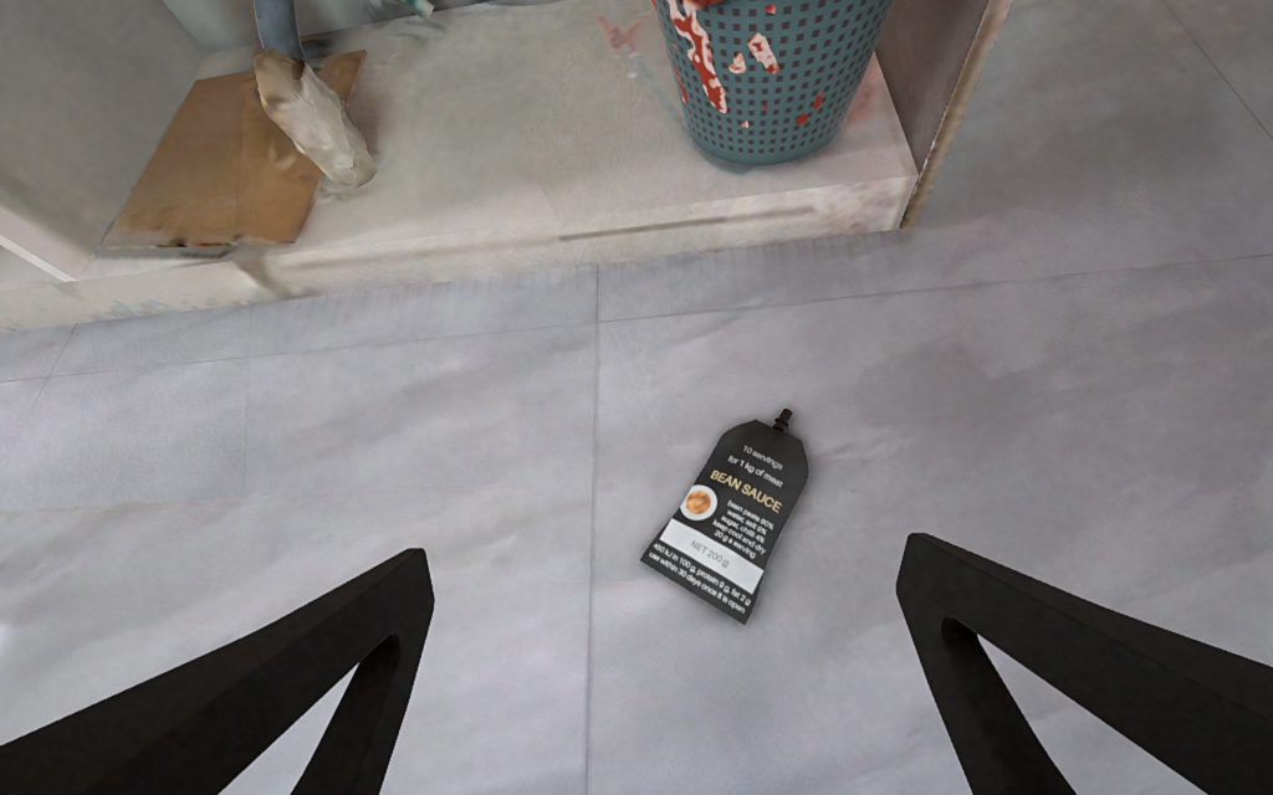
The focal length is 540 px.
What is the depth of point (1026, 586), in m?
0.072
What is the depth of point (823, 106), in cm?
55.0
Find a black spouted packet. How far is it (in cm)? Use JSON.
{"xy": [750, 463], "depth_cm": 53.7}
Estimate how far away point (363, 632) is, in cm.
7.7
